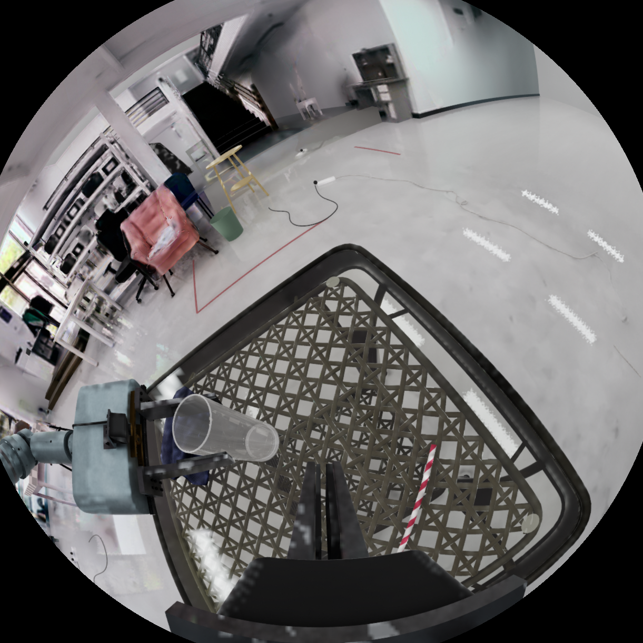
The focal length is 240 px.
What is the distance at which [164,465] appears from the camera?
16.0cm

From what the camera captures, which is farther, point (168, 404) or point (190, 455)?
point (190, 455)

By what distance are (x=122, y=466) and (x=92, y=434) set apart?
56 mm

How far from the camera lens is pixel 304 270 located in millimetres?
459

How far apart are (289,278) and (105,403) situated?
37.6 cm

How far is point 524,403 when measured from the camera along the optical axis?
201mm

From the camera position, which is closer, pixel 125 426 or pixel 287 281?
pixel 125 426

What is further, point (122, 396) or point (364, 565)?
point (122, 396)

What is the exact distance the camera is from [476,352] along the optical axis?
10.21 inches

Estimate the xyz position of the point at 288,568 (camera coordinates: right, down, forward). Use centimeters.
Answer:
(-0.4, 2.9, 1.7)

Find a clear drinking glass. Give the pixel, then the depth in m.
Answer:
(190, 431), 0.205 m

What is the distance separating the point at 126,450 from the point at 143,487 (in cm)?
4.1

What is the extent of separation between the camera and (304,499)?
0.073 m

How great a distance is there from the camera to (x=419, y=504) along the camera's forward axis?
19.5cm

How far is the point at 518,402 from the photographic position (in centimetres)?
20.6

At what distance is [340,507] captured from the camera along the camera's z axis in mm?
68

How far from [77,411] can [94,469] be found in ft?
0.255

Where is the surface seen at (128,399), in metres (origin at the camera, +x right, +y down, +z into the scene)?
(-0.208, 0.085, 0.190)
